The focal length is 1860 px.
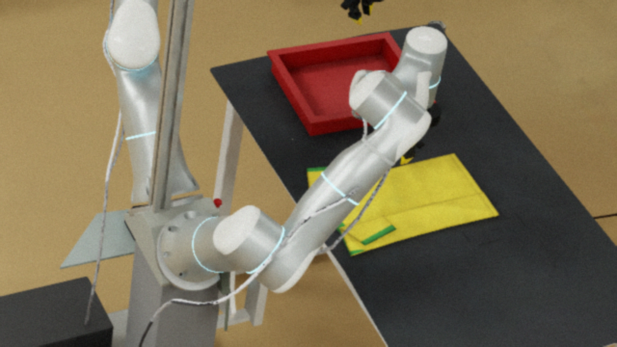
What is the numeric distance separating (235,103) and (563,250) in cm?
90.2

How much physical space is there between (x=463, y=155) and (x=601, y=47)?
5.973 ft

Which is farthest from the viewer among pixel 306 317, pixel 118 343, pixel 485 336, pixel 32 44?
pixel 32 44

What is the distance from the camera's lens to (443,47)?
4296 mm

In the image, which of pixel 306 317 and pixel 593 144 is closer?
pixel 306 317

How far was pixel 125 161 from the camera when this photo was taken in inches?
219.38

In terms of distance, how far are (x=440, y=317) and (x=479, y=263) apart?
0.215 m

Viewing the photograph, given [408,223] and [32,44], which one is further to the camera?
[32,44]

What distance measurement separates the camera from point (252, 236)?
12.647 feet

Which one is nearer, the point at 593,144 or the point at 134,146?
the point at 134,146

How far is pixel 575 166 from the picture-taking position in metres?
5.849

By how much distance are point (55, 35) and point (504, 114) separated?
178.3 centimetres

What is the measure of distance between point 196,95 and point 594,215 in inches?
50.89

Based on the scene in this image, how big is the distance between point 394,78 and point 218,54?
2.091 meters

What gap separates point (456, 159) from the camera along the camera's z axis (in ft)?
15.205

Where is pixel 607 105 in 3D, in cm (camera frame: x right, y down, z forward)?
(98.3, -22.3, 610.0)

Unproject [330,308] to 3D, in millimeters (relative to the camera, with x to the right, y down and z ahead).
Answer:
(61, 382, 5240)

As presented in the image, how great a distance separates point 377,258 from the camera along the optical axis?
434.1 cm

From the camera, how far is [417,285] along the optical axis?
4294 millimetres

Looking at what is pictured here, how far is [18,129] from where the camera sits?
5.609 meters

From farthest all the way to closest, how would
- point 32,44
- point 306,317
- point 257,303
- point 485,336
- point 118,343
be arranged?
1. point 32,44
2. point 306,317
3. point 118,343
4. point 257,303
5. point 485,336

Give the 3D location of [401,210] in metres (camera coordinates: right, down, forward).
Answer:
(0.224, 0.089, 4.467)

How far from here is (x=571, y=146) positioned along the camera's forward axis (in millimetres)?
5917
